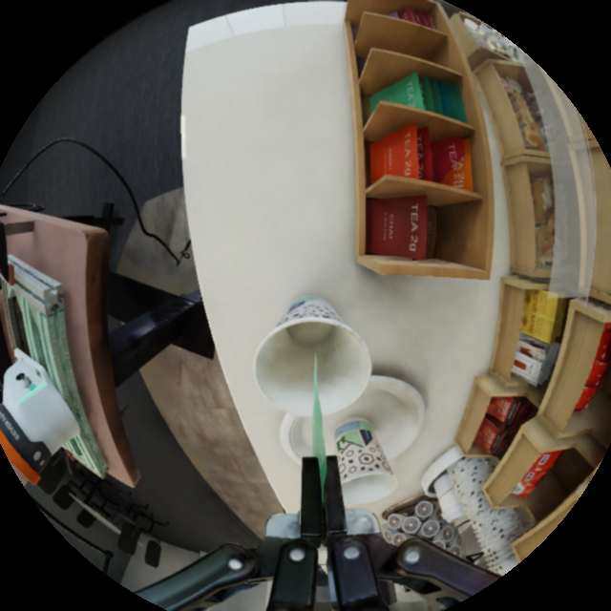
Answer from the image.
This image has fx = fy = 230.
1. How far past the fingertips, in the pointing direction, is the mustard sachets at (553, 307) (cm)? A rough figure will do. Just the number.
11
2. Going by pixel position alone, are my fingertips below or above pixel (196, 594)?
above
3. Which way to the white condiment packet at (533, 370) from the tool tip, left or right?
right
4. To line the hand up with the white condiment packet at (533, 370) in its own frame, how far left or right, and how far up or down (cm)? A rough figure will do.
right by 33 and down by 6
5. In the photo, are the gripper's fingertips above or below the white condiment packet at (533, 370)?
below
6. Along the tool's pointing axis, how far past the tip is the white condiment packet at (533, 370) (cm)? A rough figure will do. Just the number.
11
